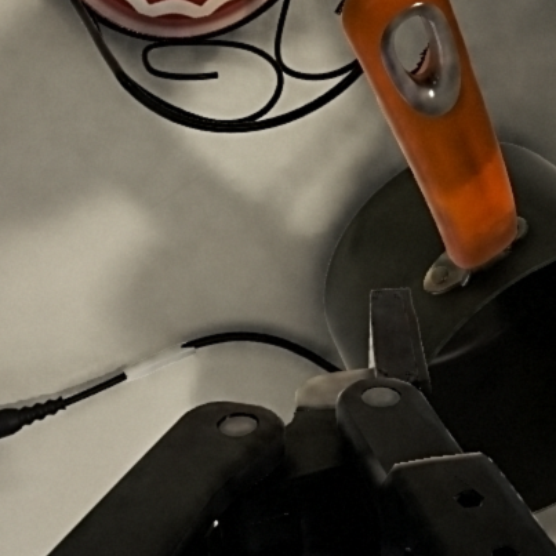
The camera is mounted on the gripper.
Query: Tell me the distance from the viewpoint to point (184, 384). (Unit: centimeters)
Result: 51.3
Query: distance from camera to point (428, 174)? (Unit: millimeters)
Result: 295
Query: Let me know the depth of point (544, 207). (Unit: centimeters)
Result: 42.1
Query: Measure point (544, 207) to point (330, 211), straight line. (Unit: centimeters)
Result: 10.8
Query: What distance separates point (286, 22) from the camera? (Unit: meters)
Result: 0.409
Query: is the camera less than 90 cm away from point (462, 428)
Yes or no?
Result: Yes
